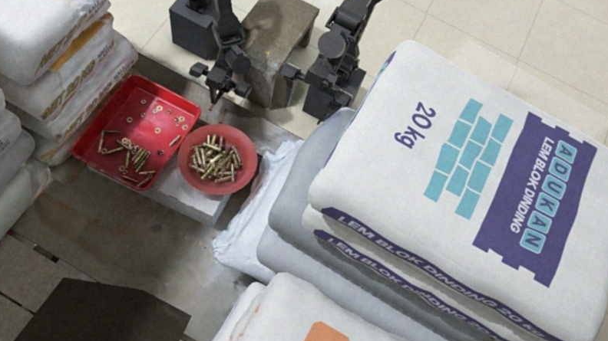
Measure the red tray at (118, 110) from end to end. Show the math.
Physical span ≈ 24.6 cm
Endpoints: (102, 107), (171, 156)
Span in pixels = √((171 − 102)² + (156 − 107)²) = 85 px
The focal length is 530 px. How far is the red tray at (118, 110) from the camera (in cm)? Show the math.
Distance from the camera = focal length × physical span / span in pixels = 530 × 24.6 / 85 = 153.4 cm
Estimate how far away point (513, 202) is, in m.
0.856
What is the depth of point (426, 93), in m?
0.919
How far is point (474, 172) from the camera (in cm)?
86.8
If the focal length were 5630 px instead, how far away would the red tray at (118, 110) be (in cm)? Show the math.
Distance from the camera = focal length × physical span / span in pixels = 5630 × 24.6 / 85 = 1629.4 cm
